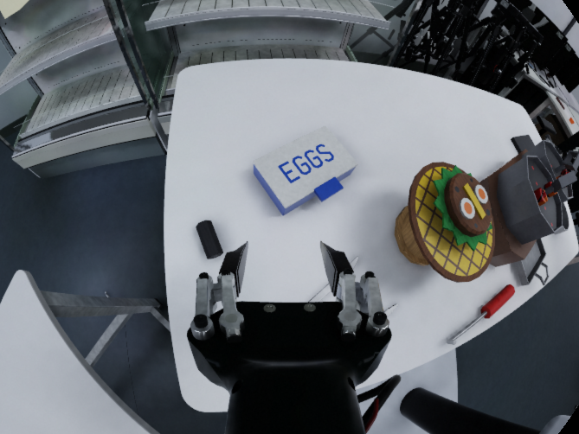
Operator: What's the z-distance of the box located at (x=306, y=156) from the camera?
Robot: 0.325 meters
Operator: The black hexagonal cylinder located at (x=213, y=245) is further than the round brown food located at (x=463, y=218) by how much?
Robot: 0.067 meters
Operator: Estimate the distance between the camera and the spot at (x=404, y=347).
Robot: 0.292 meters
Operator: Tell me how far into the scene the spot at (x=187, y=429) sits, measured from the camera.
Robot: 0.729 meters
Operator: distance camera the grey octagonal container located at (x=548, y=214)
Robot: 0.247 meters
